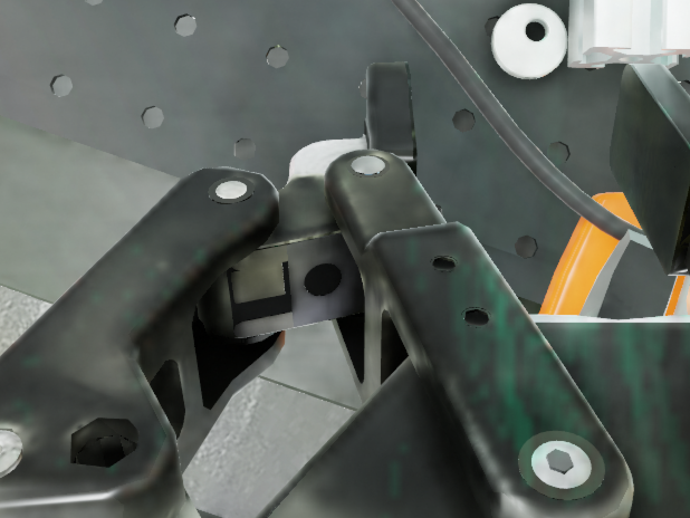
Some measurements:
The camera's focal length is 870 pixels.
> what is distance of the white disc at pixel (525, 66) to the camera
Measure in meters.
0.216 meters.
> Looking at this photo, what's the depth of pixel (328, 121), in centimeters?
22.2 centimeters.
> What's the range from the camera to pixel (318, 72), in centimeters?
22.2 centimeters.
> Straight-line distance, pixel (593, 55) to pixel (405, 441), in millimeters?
157 millimeters.
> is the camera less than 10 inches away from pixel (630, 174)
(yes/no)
Yes.
